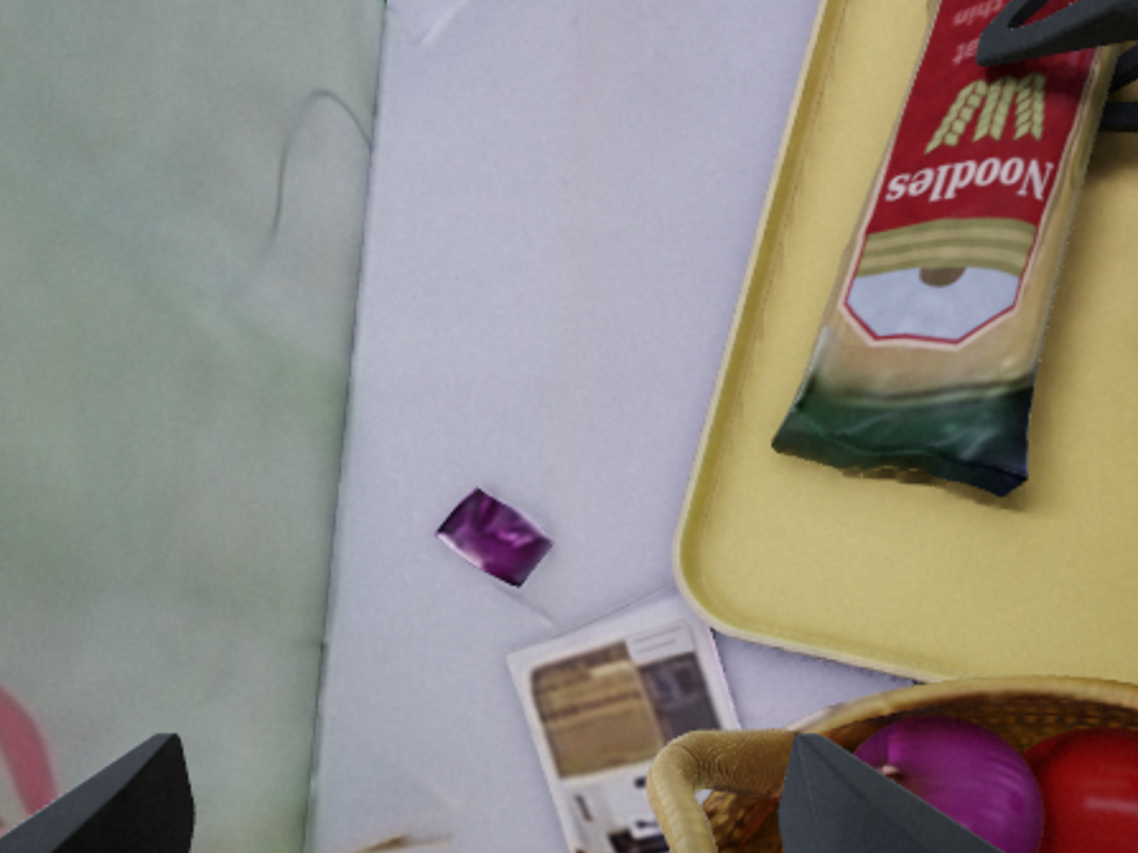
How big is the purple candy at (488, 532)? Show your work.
Real size ≈ 5.5 cm
Opposite edges: (455, 506), (534, 568)
Size in pixels = √((534 − 455)² + (568 − 506)²) = 100 px
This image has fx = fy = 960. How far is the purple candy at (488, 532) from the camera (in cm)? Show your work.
Depth = focal length × real size / size in pixels = 960 × 5.5 / 100 = 52.8 cm
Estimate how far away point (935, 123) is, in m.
0.41
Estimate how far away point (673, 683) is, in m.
0.45
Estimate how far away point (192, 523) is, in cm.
42.9
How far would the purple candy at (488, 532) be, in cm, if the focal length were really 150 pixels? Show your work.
Depth = focal length × real size / size in pixels = 150 × 5.5 / 100 = 8.2 cm
